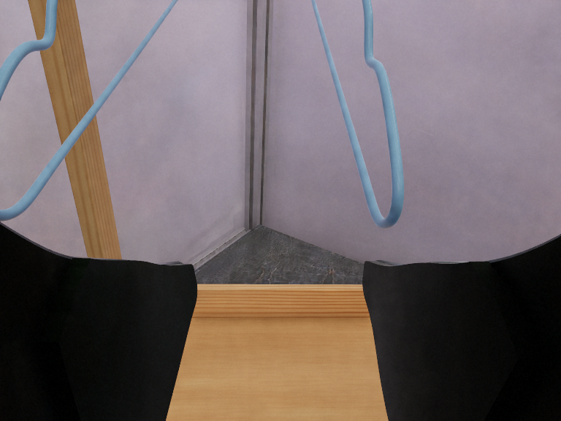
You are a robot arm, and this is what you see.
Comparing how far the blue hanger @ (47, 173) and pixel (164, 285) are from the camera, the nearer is pixel (164, 285).
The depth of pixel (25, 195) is 157mm.
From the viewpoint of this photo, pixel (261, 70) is 714mm away.
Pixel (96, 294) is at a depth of 58mm.
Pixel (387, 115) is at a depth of 148mm.
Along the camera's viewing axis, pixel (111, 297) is 64mm out.
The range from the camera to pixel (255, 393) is 486mm.
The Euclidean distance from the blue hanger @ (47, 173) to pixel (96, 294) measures 131mm.
